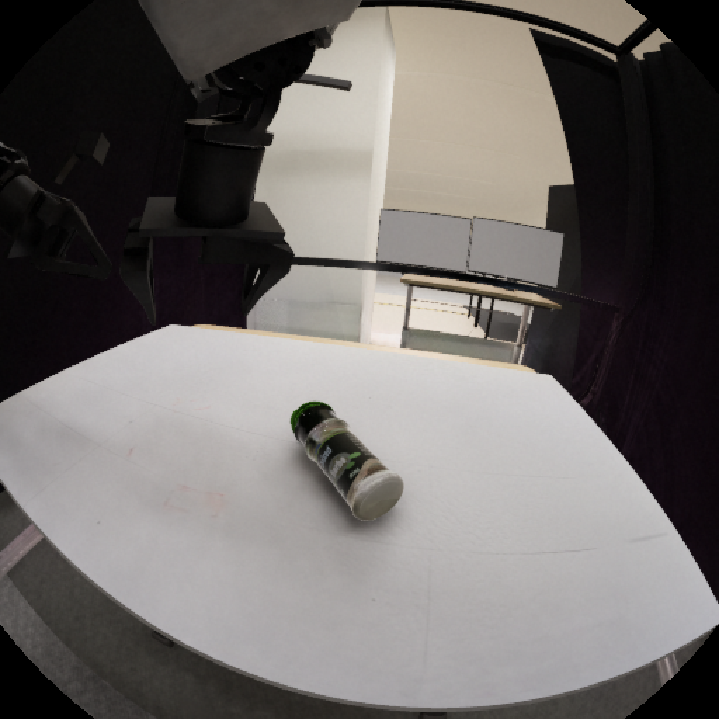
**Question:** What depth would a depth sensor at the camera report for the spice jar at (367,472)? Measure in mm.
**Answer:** 186

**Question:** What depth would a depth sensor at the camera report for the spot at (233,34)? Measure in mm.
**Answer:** 64

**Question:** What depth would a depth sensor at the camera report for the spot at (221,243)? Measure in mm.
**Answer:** 184

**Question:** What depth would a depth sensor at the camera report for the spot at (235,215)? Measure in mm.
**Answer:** 180

